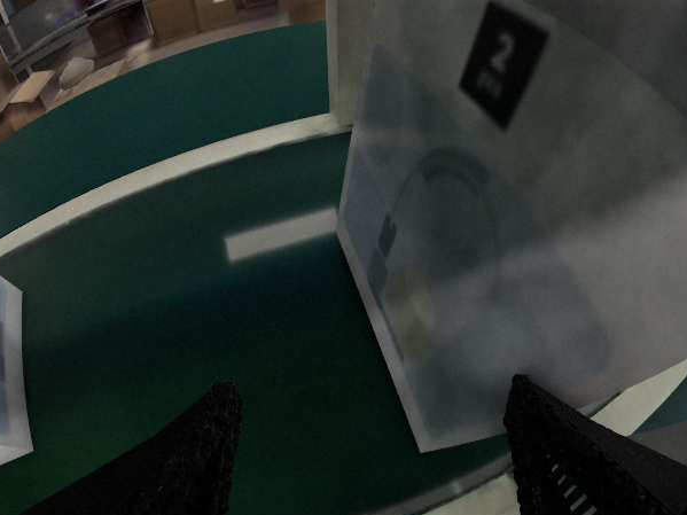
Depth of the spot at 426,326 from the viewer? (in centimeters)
16.4
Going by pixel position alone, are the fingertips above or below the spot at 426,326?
below
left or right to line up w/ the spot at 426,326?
right
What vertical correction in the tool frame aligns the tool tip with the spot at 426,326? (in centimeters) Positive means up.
-1.8
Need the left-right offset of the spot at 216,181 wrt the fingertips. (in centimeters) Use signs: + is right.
-15.0
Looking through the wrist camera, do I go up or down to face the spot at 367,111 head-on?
up
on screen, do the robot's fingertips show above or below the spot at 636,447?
above
